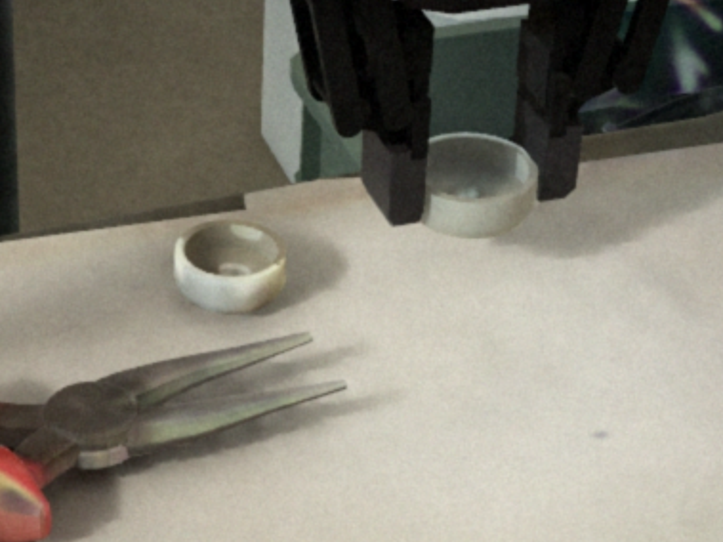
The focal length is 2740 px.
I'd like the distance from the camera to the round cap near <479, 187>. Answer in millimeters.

600 mm

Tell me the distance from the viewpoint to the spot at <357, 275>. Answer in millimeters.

606 mm

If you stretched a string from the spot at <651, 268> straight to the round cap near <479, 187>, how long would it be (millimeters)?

45 mm

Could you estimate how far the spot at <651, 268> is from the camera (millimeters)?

614 mm

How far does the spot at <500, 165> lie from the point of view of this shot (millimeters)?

605 mm

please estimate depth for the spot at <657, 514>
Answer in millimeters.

540 mm

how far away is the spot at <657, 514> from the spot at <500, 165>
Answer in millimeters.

101 mm

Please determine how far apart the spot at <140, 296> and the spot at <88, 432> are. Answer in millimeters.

67 mm

